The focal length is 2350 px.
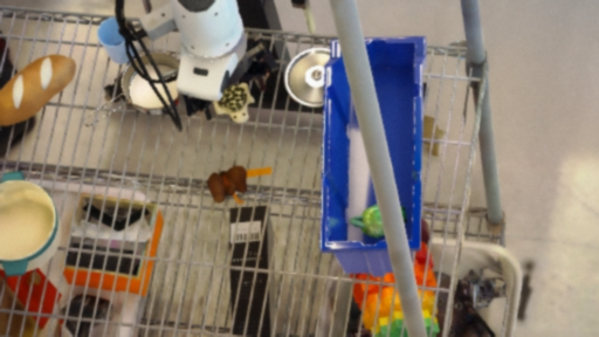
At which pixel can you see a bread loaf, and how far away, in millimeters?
[36, 81], 3434 millimeters

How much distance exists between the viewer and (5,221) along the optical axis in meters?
3.399

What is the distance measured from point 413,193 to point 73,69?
58.7cm

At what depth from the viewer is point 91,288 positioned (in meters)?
3.811

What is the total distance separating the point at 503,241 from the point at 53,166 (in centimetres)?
79.4

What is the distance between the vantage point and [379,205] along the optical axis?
2.684 m

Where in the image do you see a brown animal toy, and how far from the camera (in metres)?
(236,181), 3.366 metres

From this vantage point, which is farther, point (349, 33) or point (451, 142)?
point (451, 142)

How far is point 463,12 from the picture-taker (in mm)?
3278

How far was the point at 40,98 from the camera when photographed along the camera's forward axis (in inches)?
135.36

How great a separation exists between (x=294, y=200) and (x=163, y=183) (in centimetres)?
64.4

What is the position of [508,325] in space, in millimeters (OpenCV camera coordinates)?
(332, 251, 3734)

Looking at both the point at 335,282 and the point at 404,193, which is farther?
the point at 335,282

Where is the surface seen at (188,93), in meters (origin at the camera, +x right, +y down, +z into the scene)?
(-0.152, -0.104, 3.230)

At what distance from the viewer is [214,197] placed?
11.018 ft

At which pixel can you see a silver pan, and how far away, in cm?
(143, 95), 346.1 cm

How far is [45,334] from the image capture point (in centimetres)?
361.1

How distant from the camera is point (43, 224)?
3390mm

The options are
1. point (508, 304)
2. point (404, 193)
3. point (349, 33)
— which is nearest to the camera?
point (349, 33)

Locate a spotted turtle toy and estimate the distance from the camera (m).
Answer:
(241, 97), 3.414 m

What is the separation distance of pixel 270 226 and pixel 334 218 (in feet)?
2.329
